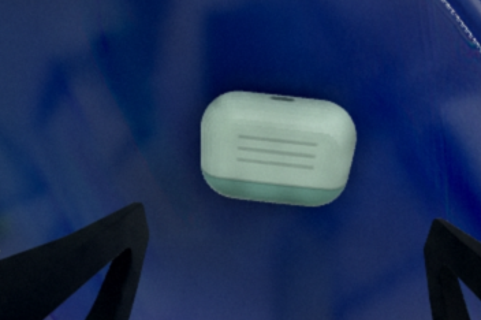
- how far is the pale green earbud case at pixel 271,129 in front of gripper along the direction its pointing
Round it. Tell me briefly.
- About 3 cm along the axis.
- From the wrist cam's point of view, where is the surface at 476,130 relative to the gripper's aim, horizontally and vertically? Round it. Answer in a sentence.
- That's 8 cm to the right and 1 cm up.
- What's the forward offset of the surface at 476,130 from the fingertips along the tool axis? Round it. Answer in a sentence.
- That'd be 5 cm.
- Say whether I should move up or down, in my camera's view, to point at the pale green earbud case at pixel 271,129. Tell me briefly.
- Up, toward the pale green earbud case at pixel 271,129.
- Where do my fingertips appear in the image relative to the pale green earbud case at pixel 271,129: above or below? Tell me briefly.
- The fingertips appear below the pale green earbud case at pixel 271,129 in the image.
